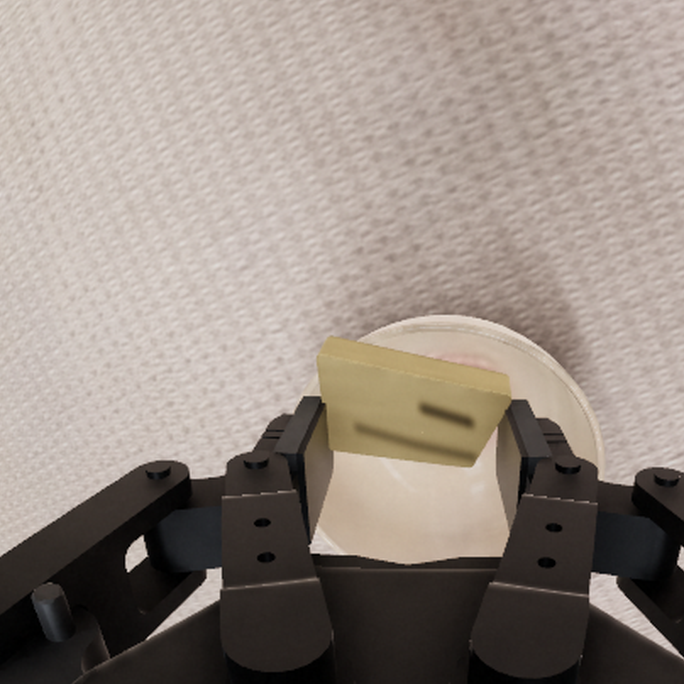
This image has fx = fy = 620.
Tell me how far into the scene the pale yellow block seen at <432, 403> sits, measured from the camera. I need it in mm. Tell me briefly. I'd say 145 mm.
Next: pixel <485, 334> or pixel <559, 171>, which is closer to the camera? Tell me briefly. Going with pixel <485, 334>.
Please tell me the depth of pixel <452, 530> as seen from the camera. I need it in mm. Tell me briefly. Roughly 261 mm from the viewpoint.
